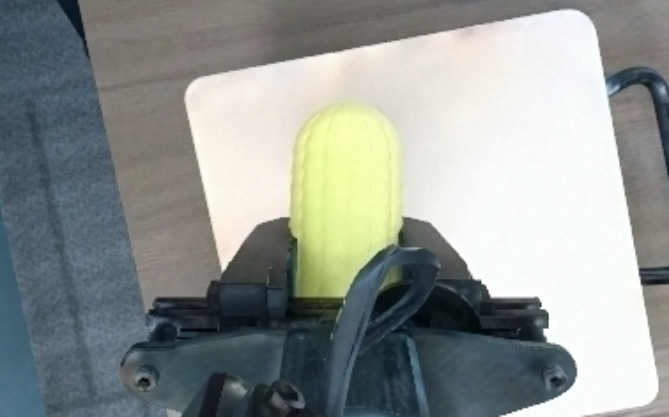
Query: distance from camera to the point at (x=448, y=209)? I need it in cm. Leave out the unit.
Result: 25.8
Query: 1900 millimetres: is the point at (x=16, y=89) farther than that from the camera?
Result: no
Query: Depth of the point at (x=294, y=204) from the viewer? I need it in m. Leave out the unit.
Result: 0.200
